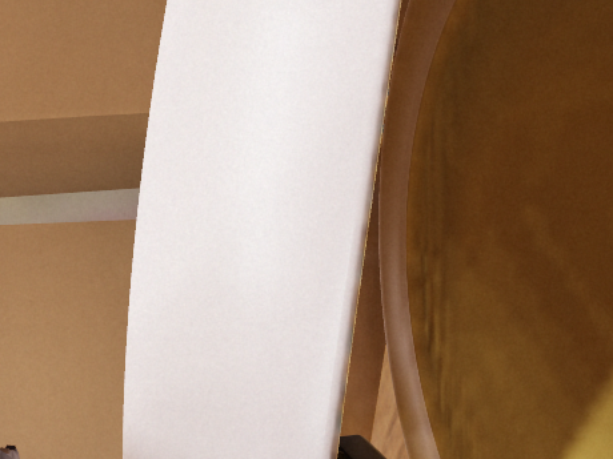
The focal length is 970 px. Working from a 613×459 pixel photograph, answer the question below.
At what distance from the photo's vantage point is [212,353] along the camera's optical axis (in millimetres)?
79

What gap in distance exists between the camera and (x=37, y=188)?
65.8 centimetres

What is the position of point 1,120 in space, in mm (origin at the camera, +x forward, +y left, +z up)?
(588, 190, 69)

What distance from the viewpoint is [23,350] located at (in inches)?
21.84

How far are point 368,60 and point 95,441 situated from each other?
48.5 centimetres

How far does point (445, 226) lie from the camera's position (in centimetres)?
19.3

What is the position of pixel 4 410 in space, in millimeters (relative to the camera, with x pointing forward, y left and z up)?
(524, 168, -101)

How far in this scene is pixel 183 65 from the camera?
81 millimetres

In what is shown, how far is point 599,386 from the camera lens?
14.8 centimetres

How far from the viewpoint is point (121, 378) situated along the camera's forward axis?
558 mm

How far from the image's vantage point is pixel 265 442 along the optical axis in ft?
0.256

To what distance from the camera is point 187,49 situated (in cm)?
8.1

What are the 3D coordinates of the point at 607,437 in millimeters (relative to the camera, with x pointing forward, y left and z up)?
(147, -43, -30)

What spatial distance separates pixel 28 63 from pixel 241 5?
50.8 centimetres
